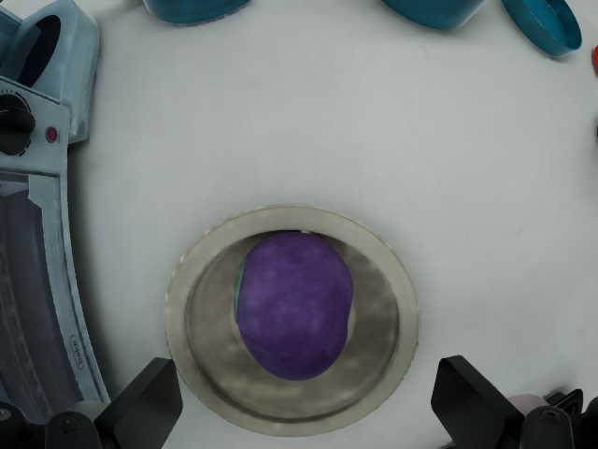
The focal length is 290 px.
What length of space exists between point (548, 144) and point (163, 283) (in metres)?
0.352

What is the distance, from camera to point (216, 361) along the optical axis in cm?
17.9

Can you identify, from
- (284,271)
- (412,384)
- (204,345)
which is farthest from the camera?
(412,384)

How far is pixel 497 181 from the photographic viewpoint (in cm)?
19.0

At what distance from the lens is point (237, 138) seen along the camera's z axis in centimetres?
18.9

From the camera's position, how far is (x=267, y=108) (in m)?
0.188

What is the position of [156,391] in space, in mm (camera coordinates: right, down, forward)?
(-39, 46, 63)

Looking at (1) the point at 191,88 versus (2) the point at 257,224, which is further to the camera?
(1) the point at 191,88

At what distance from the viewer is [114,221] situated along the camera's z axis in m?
0.191

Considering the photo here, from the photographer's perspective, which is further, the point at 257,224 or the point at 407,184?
the point at 407,184

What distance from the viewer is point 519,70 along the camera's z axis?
0.609 ft

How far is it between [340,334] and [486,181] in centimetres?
16.2

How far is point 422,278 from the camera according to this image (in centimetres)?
19.3

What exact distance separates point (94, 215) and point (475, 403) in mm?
257

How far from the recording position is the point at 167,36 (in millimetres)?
185

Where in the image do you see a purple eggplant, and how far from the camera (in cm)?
(282, 282), 12.6 cm

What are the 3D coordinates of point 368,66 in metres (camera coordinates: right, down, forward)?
(0.052, -0.117, 0.187)

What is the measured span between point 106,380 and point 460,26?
1.477 ft
